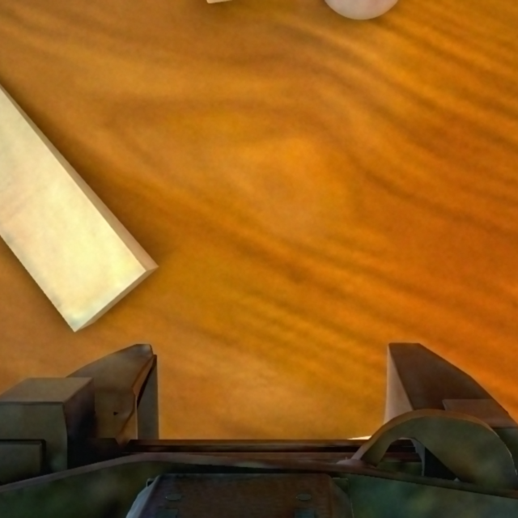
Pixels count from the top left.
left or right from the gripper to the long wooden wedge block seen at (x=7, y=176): left
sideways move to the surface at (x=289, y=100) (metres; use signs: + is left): -0.003
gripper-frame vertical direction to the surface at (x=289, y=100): up
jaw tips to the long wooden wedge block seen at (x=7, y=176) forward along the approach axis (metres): 0.062
